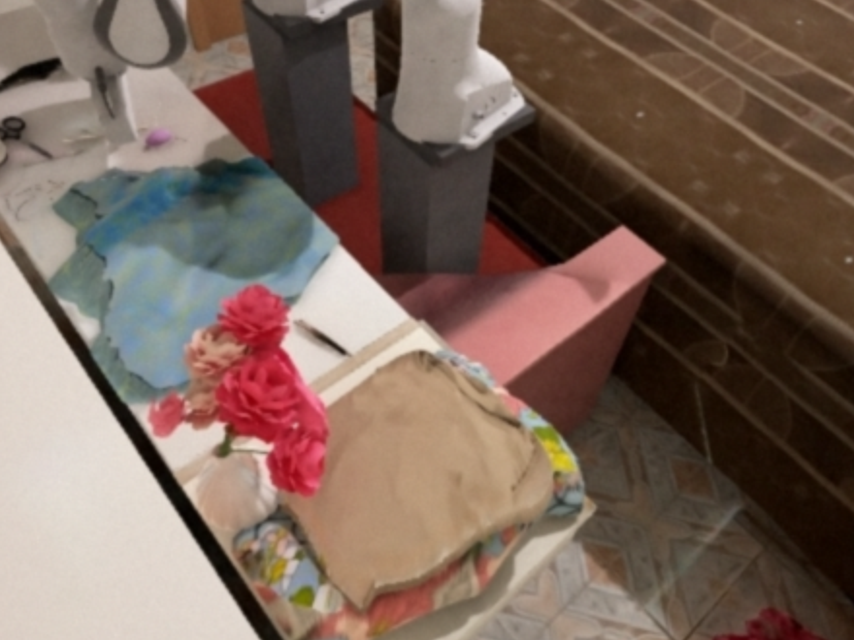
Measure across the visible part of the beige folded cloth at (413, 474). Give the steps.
Real size ≈ 23.7 cm
Endpoints: (310, 547), (509, 407)
Size in pixels = √((509 - 310)² + (547 - 407)²) = 243 px
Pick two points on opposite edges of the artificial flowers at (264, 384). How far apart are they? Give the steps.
Real size ≈ 13.2 cm
Endpoints: (184, 350), (325, 411)
Size in pixels = √((325 - 184)² + (411 - 350)²) = 154 px
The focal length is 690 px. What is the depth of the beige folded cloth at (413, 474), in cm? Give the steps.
Distance = focal length × real size / size in pixels = 690 × 23.7 / 243 = 67.3 cm
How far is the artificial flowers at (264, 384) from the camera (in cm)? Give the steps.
Distance = focal length × real size / size in pixels = 690 × 13.2 / 154 = 59.1 cm
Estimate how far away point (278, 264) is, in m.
0.902
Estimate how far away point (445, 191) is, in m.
1.149
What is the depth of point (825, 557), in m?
1.489
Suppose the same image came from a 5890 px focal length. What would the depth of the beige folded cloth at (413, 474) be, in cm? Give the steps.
Distance = focal length × real size / size in pixels = 5890 × 23.7 / 243 = 574.5 cm
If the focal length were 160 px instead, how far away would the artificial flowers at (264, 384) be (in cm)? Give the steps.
Distance = focal length × real size / size in pixels = 160 × 13.2 / 154 = 13.7 cm
